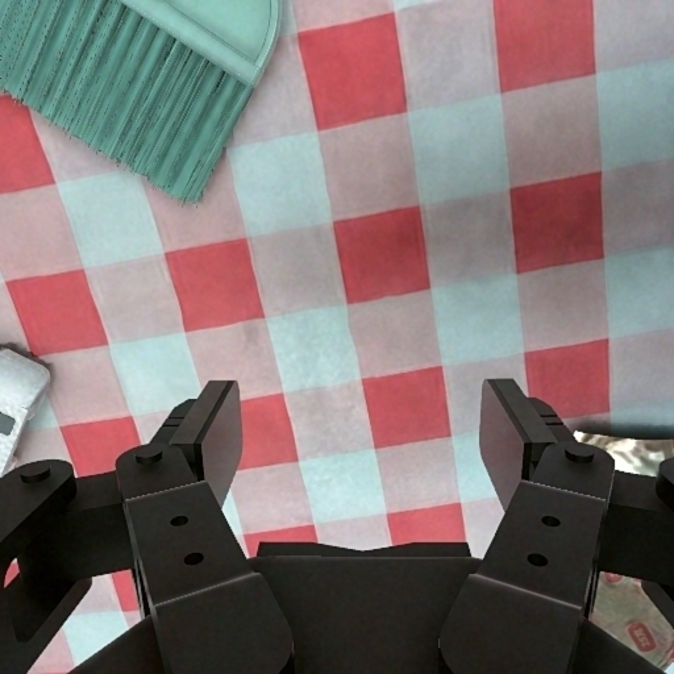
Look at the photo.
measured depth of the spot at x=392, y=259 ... 28 cm
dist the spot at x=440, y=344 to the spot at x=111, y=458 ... 19 cm
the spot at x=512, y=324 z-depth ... 29 cm
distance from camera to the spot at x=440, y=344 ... 30 cm
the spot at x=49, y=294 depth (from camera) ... 29 cm
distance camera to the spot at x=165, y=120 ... 26 cm
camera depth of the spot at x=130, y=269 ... 29 cm
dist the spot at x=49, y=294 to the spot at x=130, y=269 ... 4 cm
